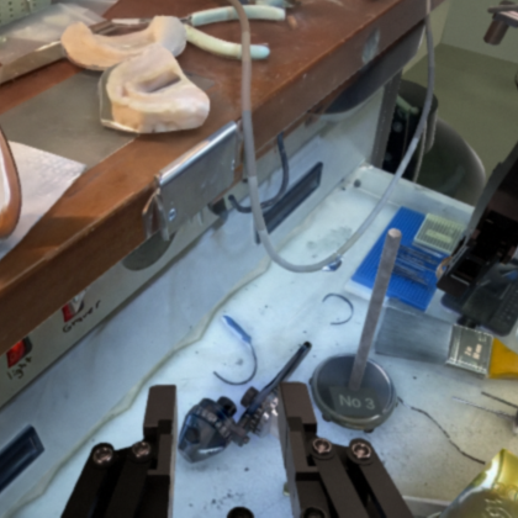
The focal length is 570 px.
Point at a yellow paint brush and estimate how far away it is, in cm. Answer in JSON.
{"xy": [469, 357], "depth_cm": 50.9}
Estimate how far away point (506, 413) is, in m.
0.472
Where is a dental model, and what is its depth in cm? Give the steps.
Location: (144, 82)
Opposite edges: (100, 93), (193, 84)
Span in the image = √((193 − 100)² + (93 − 84)²) = 93 px
Actual span ≈ 5.1 cm
Depth = focal length × actual span / span in the image = 570 × 5.1 / 93 = 31.3 cm
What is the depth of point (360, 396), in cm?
48.7
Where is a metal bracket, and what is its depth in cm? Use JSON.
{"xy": [197, 174], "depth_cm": 31.2}
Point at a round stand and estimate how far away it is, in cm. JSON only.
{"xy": [369, 390], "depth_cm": 49.1}
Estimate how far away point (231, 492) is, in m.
0.443
